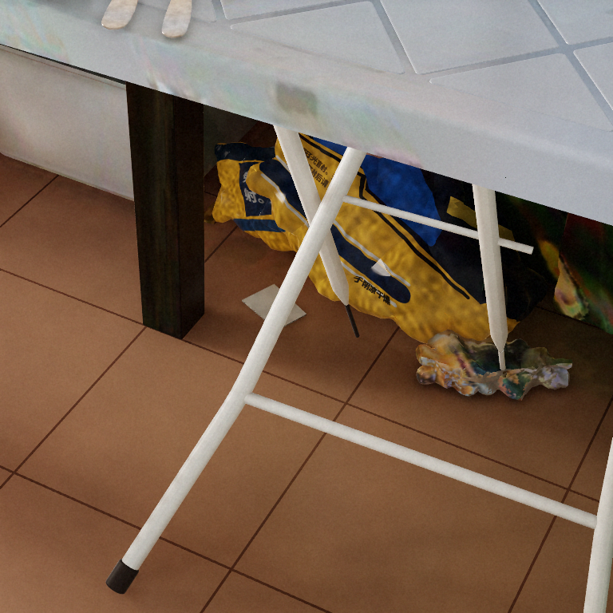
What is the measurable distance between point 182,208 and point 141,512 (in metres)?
0.38

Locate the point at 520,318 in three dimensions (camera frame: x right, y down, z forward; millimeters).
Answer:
(290, 17, 1845)

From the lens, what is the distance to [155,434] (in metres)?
1.69

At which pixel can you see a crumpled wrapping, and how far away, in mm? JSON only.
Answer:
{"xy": [471, 376], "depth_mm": 1721}

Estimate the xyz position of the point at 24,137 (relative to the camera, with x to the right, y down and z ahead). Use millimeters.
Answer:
(-426, -255, 2050)

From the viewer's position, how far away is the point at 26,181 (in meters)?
2.06

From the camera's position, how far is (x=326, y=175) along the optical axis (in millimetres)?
1782

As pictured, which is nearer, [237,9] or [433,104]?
[433,104]

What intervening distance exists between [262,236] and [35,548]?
595 millimetres

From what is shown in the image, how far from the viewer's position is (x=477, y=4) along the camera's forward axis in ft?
3.06

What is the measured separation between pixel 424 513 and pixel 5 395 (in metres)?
0.55

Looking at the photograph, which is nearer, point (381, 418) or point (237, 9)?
point (237, 9)

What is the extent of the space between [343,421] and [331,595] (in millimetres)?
268

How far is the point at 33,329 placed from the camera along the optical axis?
5.972ft

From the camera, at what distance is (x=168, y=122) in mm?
1583

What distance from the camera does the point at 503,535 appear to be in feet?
5.20

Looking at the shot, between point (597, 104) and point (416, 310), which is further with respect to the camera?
point (416, 310)

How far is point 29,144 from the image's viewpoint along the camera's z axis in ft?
6.75
